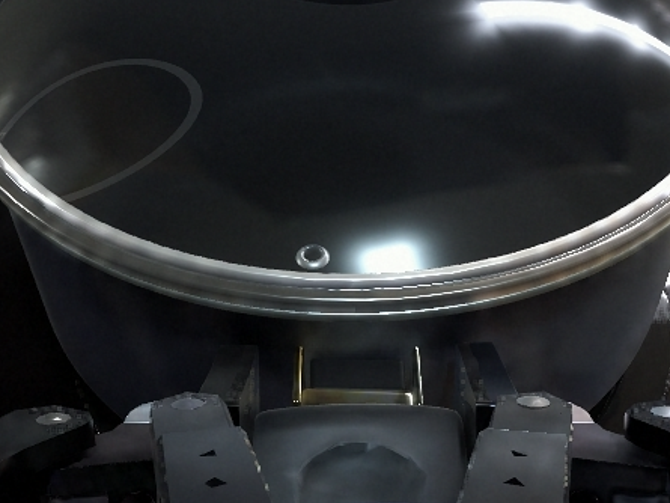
Operator: Could you check which is nearer to the camera, the point at (127, 342) or the point at (57, 432)? Tell me briefly.
Robot: The point at (57, 432) is nearer the lens.
Operator: Quick one: depth of the point at (417, 425)? Tell me briefly.
Robot: Looks like 17.5 centimetres.
Operator: From this vantage point, how far off is the point at (286, 404)? Tell me briefly.
Robot: Depth: 21.1 centimetres.
Operator: Depth-wise, which is further back, the point at (36, 243) or the point at (336, 303)? Tell me briefly.
Robot: It's the point at (36, 243).
Operator: How far back from the lens is the point at (213, 283)? Tell me briefly.
Robot: Roughly 18.2 centimetres.
